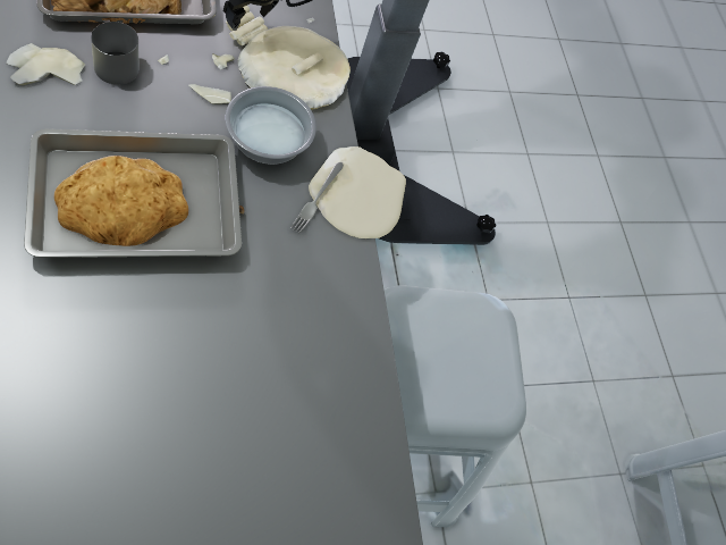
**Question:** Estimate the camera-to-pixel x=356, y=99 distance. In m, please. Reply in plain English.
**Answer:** I'd say 2.52 m.

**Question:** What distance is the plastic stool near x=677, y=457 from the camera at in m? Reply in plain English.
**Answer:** About 2.25 m.

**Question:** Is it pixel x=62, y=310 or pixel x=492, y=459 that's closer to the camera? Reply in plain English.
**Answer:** Pixel x=62, y=310 is nearer the lens.

